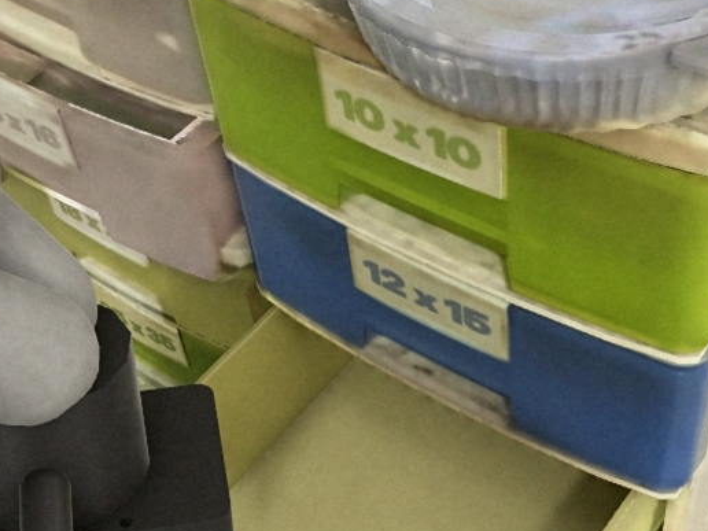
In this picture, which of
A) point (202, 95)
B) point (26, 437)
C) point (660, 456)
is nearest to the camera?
point (26, 437)

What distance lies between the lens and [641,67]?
36.4 centimetres

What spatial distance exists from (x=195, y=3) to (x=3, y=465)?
0.247 metres

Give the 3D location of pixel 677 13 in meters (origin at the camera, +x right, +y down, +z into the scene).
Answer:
(0.111, -0.086, 0.418)

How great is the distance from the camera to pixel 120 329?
35.8cm

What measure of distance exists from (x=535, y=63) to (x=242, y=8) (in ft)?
0.541

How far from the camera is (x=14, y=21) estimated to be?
2.160ft

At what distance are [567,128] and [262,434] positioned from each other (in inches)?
13.35

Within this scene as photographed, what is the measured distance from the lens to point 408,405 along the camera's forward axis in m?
0.697

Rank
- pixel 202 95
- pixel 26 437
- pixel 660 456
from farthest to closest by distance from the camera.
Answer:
pixel 202 95
pixel 660 456
pixel 26 437

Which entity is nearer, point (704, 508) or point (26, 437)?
point (26, 437)

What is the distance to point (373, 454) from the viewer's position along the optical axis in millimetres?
675

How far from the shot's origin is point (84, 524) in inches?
13.89

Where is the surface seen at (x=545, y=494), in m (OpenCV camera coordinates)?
(0.103, 0.124, 0.644)

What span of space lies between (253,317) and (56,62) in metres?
0.177

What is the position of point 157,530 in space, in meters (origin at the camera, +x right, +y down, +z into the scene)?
(-0.058, 0.078, 0.352)

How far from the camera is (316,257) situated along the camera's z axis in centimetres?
58.0

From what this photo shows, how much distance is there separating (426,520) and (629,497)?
13.7 cm

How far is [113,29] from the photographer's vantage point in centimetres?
59.9

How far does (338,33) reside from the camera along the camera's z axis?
0.459 m

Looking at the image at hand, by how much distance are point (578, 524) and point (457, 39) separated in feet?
1.113

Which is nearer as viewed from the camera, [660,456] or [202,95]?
[660,456]
